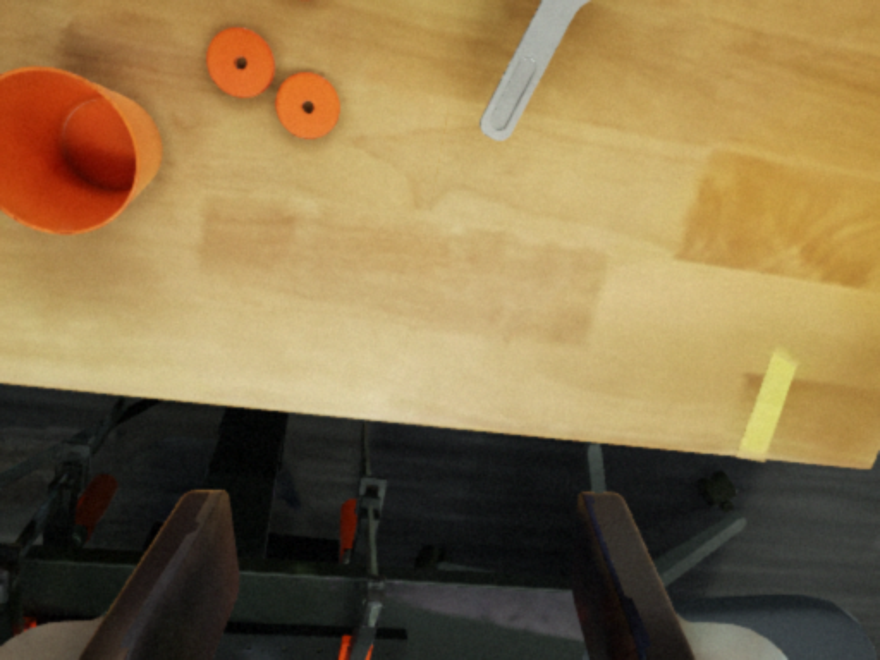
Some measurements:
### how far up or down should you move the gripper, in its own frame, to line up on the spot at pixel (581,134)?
46 millimeters up

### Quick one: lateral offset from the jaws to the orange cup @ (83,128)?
200 millimeters to the left

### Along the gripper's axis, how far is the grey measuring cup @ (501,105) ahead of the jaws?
279 millimeters

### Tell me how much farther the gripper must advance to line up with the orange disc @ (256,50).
304 millimeters

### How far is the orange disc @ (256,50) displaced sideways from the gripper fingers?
98 millimeters to the left

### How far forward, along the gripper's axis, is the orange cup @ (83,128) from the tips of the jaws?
296 millimeters

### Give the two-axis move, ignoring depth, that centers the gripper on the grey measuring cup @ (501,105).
40 millimeters to the right, then 66 millimeters up

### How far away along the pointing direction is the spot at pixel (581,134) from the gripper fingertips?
341 millimeters

